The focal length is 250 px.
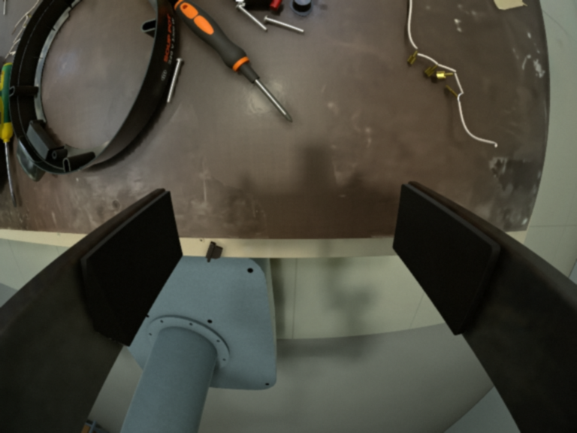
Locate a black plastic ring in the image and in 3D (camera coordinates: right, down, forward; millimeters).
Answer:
(28, 114), at (-310, -122, 165)

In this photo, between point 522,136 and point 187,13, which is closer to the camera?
point 187,13

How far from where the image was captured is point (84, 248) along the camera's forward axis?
44mm

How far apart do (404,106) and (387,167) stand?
60 mm

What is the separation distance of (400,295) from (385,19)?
3.569 feet

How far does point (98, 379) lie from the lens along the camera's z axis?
0.04m

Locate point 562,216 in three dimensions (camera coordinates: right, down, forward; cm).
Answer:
(175.3, 0.2, 91.0)

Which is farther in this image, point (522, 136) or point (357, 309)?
point (357, 309)

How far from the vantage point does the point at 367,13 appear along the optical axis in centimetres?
16.7

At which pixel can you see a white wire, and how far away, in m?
(411, 61), 0.178 m

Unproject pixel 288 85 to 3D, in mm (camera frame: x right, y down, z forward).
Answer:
(0, -111, 193)

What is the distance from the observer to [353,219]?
23.7 cm

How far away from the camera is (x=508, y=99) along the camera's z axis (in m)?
0.19

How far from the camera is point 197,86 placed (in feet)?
0.62

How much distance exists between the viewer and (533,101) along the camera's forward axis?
7.26 inches

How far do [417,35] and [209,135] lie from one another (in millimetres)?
219

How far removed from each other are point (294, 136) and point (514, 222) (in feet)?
1.04

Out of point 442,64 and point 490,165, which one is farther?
point 490,165

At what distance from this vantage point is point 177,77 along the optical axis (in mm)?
186
